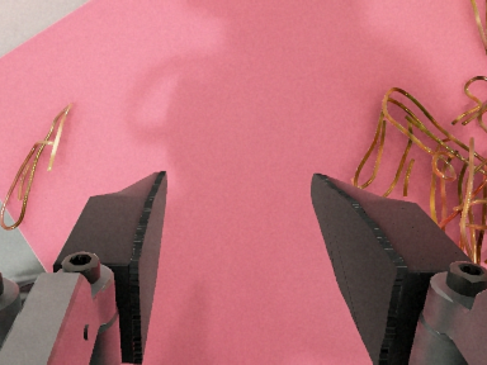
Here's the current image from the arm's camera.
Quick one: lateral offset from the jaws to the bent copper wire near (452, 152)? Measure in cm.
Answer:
right by 10.1 centimetres
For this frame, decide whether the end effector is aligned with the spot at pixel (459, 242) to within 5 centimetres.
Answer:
no
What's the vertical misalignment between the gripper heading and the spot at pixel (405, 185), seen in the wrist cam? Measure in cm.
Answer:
down by 3.3 centimetres
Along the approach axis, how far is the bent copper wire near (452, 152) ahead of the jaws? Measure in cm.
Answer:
8.2 centimetres
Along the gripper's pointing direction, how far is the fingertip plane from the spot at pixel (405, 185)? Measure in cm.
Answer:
7.9 centimetres
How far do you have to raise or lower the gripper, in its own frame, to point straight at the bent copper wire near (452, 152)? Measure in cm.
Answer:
down by 1.8 centimetres
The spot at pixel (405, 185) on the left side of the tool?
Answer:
no
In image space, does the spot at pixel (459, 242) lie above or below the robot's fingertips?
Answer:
below
